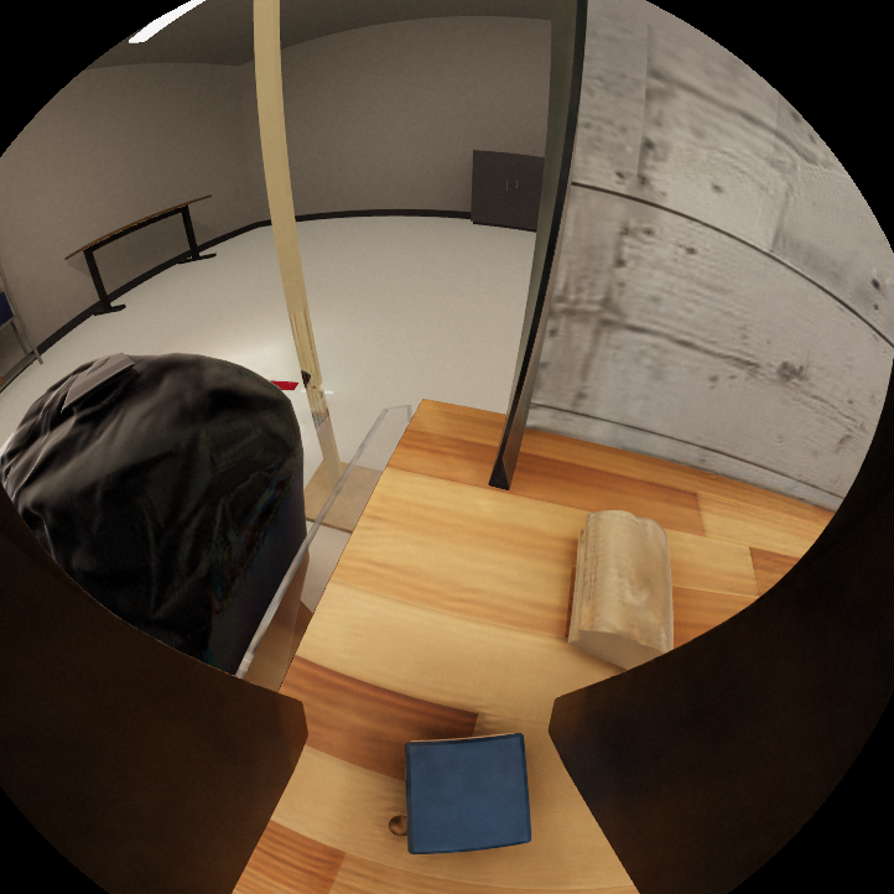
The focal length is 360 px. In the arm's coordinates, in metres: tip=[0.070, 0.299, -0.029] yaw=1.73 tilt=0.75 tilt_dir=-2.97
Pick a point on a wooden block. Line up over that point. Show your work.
Wooden block: pixel (617, 620)
Where the gripper would land: (427, 726)
Error right in the picture ≈ 0.056 m
Error up in the picture ≈ 0.023 m
Picture right, in the arm's axes = (cos(yaw), sin(yaw)) = (cos(1.73), sin(1.73)) = (-0.159, 0.987)
Picture up, in the arm's axes = (-sin(yaw), cos(yaw)) = (-0.987, -0.159)
Move = error right × picture right + error up × picture up = 0.056 × (-0.159, 0.987) + 0.023 × (-0.987, -0.159) = (-0.032, 0.052) m
Goal = tip + move = (0.070, 0.299) + (-0.032, 0.052) = (0.038, 0.351) m
Length of the move = √((-0.032)² + 0.052²) = 0.061 m
Lined up already (within 0.02 m)? 0.061 ≥ 0.02, so no
